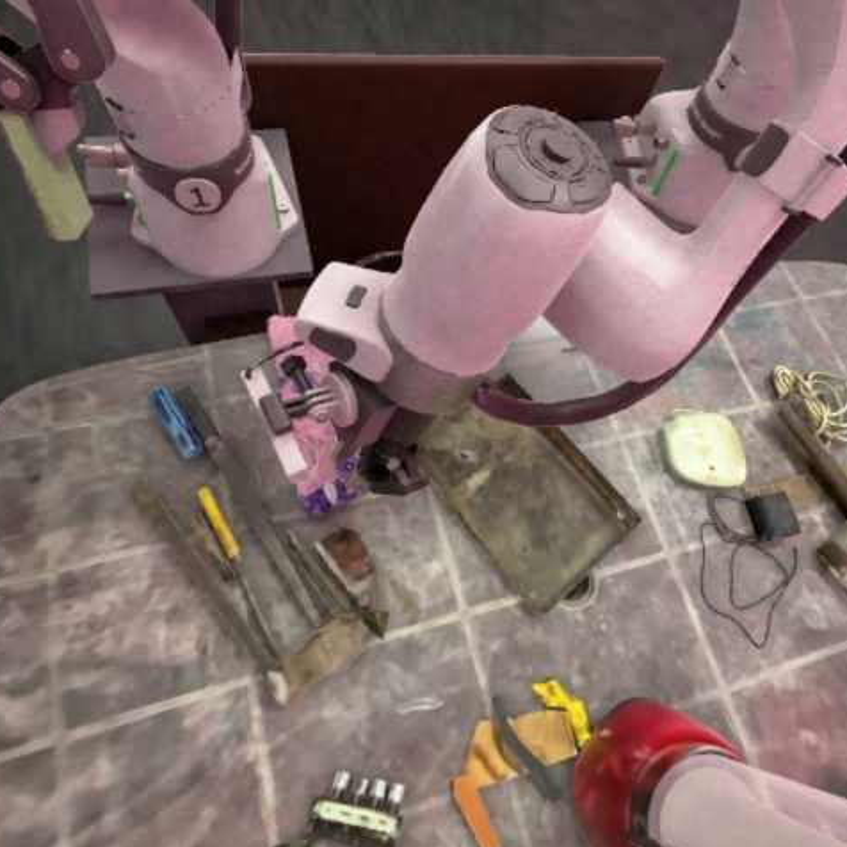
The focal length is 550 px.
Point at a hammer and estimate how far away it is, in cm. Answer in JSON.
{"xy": [298, 677], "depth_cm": 47.0}
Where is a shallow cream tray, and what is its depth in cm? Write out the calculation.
Position in the image: (707, 459)
Edge pixels: (665, 448), (741, 448)
Apparent span = 741 − 665 = 76 px
Actual span ≈ 9.3 cm
Distance = focal length × actual span ÷ apparent span = 550 × 9.3 ÷ 76 = 67.3 cm
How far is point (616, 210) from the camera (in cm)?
33.3
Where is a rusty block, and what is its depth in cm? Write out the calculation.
Position in the image: (362, 588)
Edge pixels: (331, 533), (378, 596)
Apparent span = √((378 − 331)² + (596 − 533)²) = 79 px
Actual span ≈ 7.6 cm
Distance = focal length × actual span ÷ apparent span = 550 × 7.6 ÷ 79 = 52.9 cm
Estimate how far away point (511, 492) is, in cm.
60.0
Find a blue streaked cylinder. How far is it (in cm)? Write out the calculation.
Position in the image: (180, 427)
Edge pixels: (155, 389), (195, 455)
Apparent span = √((195 − 155)² + (455 − 389)²) = 77 px
Actual span ≈ 8.0 cm
Distance = focal length × actual span ÷ apparent span = 550 × 8.0 ÷ 77 = 57.1 cm
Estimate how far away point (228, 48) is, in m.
0.507
